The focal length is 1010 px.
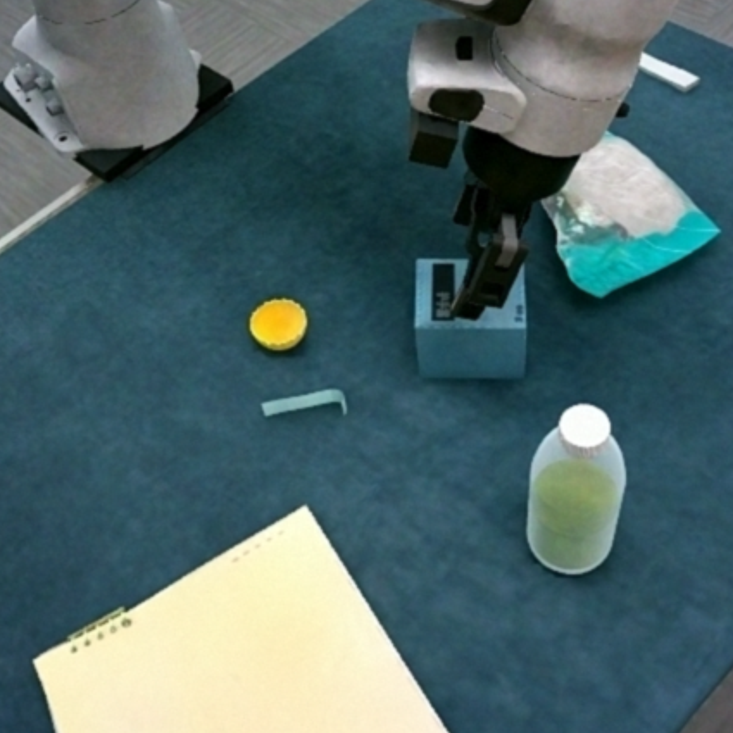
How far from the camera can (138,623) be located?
72.4 cm

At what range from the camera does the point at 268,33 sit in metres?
2.317

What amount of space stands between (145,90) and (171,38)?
0.203 ft

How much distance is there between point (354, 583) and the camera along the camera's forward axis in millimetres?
730

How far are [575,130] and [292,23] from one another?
6.175 feet

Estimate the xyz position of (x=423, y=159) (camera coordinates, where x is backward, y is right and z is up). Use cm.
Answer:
(-61.5, 3.5, 12.7)

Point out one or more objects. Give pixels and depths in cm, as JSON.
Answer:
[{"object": "yellow scalloped small cup", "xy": [278, 321], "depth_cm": 87.0}, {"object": "white strip", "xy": [680, 81], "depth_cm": 99.5}, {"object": "translucent bottle", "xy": [561, 509], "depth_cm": 63.9}, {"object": "long pale strip", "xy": [295, 402], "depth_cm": 81.5}]

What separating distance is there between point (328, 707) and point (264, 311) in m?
0.338

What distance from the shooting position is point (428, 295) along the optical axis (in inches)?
31.07

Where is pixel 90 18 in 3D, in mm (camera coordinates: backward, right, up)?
(-898, -245, 310)

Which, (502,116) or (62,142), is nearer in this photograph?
(502,116)

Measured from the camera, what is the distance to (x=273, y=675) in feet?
2.253

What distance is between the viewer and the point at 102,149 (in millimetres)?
1005

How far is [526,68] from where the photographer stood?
568mm

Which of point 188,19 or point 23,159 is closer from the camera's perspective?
point 23,159

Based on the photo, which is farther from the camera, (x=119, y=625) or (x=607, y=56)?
(x=119, y=625)

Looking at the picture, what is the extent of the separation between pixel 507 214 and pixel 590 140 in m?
0.079

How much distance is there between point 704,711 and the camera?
1369mm
